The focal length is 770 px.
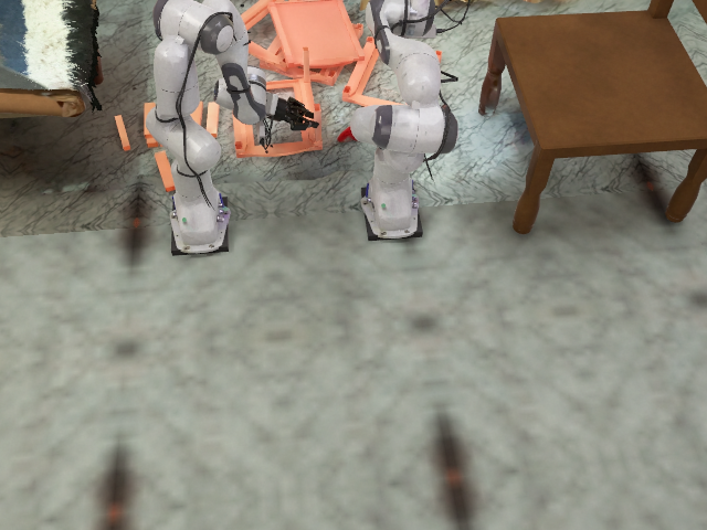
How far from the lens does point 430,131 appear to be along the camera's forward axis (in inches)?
72.54

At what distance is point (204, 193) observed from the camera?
7.270 feet

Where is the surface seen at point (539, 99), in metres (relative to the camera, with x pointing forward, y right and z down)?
(2.225, 0.538, -0.478)

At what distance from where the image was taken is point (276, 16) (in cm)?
289.4

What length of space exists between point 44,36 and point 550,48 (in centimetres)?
152.5

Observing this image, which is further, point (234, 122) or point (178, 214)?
point (234, 122)

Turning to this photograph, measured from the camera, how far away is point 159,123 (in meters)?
2.103

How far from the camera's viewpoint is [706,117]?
2192mm

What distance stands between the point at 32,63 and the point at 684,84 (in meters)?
1.908

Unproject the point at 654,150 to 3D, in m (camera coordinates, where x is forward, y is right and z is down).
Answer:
(2.166, 0.850, -0.323)

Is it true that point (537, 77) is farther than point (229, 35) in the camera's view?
Yes

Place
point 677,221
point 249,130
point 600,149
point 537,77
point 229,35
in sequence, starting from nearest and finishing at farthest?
point 229,35 → point 600,149 → point 537,77 → point 677,221 → point 249,130

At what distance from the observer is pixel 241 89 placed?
2197mm

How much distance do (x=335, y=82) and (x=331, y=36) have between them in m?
0.182

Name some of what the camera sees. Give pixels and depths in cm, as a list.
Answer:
- wooden chair (581,56): 234.4 cm

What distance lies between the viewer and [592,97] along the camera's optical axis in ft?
7.331

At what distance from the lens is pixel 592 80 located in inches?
89.80

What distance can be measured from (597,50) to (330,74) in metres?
0.957
